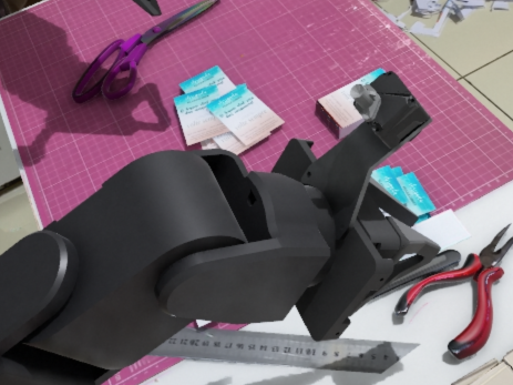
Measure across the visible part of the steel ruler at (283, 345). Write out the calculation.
Physical size: about 2.7 cm
Opposite edges: (282, 365), (285, 334)
Apparent size = sqrt((285 - 282)^2 + (365 - 334)^2) = 31 px
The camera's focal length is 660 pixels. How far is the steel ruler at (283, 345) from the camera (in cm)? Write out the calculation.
Depth = focal length * physical size / apparent size = 660 * 2.7 / 31 = 57.5 cm
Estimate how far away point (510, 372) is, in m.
0.493
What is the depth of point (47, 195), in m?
0.687
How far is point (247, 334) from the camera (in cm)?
55.5
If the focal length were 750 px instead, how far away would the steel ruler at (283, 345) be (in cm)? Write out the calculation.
Depth = focal length * physical size / apparent size = 750 * 2.7 / 31 = 65.3 cm
